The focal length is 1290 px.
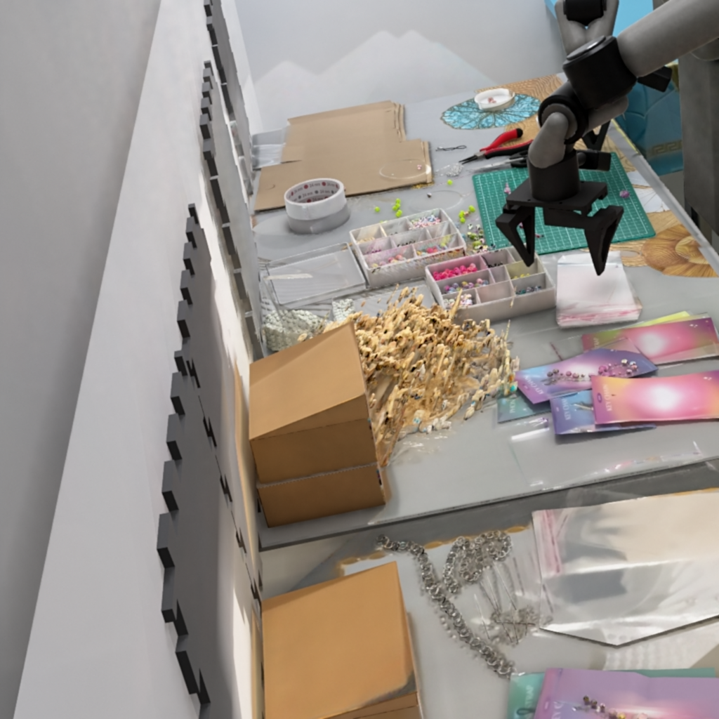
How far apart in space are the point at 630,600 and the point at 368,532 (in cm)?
27.5

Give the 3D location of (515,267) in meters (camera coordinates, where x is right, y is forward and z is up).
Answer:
(0.199, 1.652, 0.118)

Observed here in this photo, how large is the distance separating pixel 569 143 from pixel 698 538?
471 millimetres

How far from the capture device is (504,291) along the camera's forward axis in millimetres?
1617

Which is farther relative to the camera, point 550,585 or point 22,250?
point 550,585

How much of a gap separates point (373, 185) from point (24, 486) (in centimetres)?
141.4

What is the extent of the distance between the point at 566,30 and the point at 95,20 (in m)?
0.831

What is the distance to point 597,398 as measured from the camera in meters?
1.371

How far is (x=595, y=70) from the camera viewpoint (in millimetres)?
1346

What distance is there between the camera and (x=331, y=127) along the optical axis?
225.1 centimetres

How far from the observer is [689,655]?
106.0cm

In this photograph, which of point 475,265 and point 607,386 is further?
point 475,265

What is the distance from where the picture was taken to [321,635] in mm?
1073

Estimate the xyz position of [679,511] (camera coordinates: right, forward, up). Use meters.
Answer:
(0.300, 1.213, -0.143)

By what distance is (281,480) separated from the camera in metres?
1.282

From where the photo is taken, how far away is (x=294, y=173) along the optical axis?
6.878ft
